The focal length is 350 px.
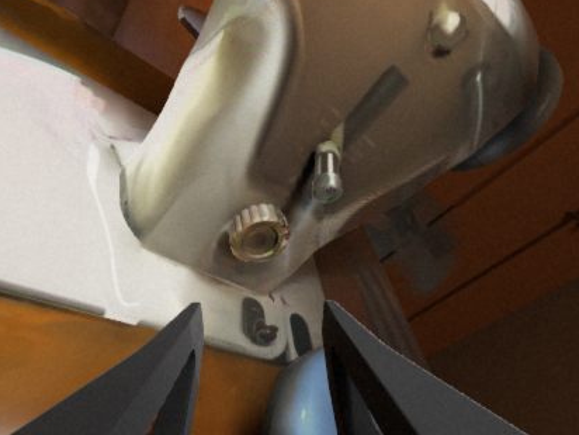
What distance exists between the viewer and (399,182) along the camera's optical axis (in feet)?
0.56

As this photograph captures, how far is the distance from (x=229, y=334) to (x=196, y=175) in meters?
0.08

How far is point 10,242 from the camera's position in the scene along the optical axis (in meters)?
0.13

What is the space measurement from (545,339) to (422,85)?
1.39 metres

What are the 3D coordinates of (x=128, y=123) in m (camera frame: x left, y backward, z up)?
(0.113, -0.234, 0.066)

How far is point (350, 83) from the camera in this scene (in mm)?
136

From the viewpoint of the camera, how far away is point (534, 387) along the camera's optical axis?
117.3 cm

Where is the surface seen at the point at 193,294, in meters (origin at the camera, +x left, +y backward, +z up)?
(0.050, -0.173, -0.039)

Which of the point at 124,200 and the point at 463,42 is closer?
the point at 463,42

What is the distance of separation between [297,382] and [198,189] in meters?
0.10

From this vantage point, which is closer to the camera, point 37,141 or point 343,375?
point 343,375

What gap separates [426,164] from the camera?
165 millimetres

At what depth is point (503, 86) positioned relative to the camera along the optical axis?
0.14 meters

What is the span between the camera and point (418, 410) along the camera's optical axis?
0.06 metres

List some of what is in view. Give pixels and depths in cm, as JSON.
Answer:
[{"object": "round machine dial", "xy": [256, 241], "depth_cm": 16.4}, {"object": "silver sewing machine lever", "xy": [323, 159], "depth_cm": 14.0}]

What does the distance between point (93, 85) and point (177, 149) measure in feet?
0.45

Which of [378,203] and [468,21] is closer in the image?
[468,21]

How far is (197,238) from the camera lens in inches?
6.87
